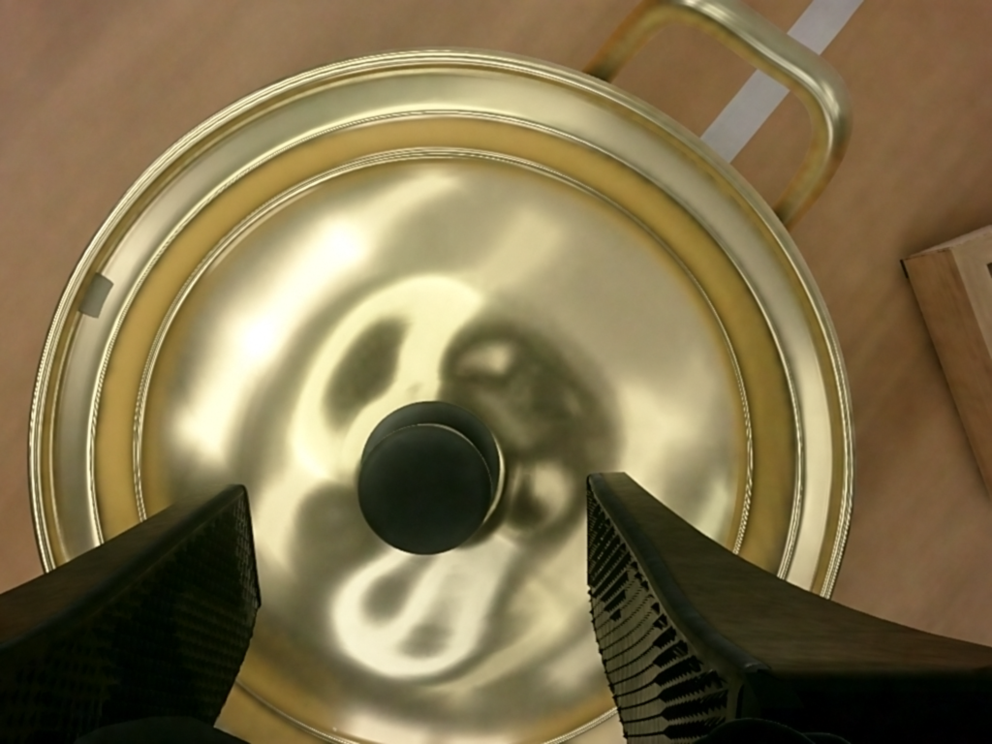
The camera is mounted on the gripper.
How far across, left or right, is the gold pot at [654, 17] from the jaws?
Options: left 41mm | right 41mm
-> right 41mm
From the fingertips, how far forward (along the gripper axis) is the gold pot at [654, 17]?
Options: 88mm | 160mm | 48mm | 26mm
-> 48mm
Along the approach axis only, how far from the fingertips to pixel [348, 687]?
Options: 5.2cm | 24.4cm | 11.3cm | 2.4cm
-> 2.4cm
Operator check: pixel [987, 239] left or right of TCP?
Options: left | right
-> right
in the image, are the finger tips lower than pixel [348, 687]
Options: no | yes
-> no
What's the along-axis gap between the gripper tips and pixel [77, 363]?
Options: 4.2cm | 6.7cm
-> 4.2cm
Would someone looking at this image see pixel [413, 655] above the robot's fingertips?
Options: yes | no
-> no
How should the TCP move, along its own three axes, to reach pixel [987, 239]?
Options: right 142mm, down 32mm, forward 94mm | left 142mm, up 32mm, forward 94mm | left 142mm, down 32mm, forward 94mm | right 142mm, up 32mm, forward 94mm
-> right 142mm, up 32mm, forward 94mm
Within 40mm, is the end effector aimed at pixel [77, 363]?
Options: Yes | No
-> No
